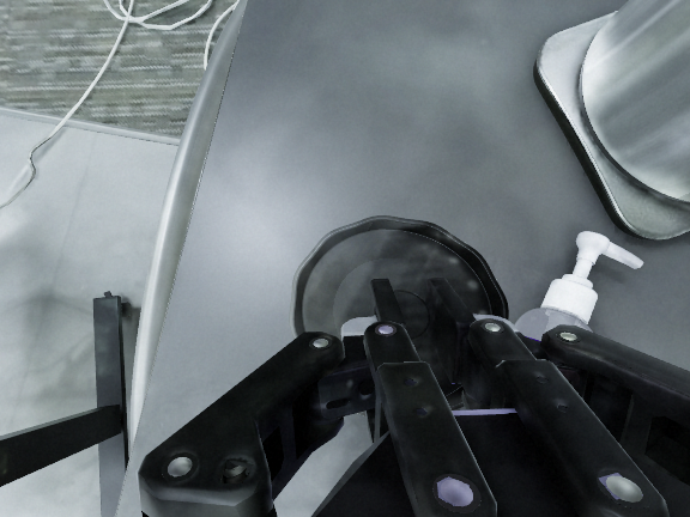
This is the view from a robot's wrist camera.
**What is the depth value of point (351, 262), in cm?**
17.9 cm

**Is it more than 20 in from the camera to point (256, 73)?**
No

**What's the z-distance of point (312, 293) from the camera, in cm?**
17.6 cm

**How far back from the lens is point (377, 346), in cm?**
11.3 cm

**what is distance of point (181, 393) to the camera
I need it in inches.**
11.1 in

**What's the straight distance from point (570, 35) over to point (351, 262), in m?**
0.270 m

